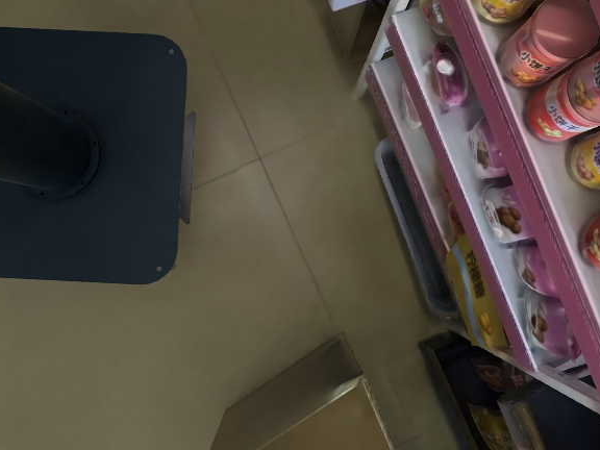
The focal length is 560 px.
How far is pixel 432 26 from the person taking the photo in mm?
867

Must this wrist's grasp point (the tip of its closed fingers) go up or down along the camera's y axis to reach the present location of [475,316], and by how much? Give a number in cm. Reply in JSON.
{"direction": "down", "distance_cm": 14.2}

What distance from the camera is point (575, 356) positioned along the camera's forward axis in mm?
775

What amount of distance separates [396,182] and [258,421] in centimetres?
67.2

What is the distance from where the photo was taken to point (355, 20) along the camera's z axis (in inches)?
47.16

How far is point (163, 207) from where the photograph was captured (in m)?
1.167

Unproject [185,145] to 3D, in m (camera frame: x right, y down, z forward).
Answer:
(-0.264, -0.184, 1.291)

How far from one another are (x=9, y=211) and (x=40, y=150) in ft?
0.987

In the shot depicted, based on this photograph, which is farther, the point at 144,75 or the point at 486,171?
the point at 144,75

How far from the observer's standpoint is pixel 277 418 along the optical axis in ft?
3.452

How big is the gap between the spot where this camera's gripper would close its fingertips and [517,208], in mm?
788

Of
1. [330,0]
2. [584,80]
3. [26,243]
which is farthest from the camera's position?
[26,243]

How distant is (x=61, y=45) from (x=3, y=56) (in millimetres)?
125

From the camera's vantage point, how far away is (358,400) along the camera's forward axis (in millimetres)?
1407

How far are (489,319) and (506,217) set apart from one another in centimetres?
25.4

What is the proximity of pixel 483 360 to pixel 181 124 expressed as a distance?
2.747 ft

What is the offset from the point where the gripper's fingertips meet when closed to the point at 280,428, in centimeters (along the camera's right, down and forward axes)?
(-3.3, 32.9, 90.0)

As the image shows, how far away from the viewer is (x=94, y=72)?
1173 millimetres

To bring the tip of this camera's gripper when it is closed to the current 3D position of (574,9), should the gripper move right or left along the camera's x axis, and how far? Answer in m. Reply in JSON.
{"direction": "right", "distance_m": 0.264}

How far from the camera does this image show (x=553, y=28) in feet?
1.772

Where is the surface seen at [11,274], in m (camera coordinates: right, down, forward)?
(-0.602, 0.104, 1.159)

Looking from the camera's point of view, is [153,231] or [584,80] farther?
[153,231]

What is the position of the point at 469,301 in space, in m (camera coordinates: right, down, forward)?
(0.316, 0.143, 1.054)

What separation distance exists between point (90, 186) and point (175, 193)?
0.180 meters

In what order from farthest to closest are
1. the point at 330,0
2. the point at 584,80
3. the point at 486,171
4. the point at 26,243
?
1. the point at 26,243
2. the point at 330,0
3. the point at 486,171
4. the point at 584,80

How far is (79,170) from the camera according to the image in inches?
44.21

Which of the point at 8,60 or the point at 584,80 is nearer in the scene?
the point at 584,80
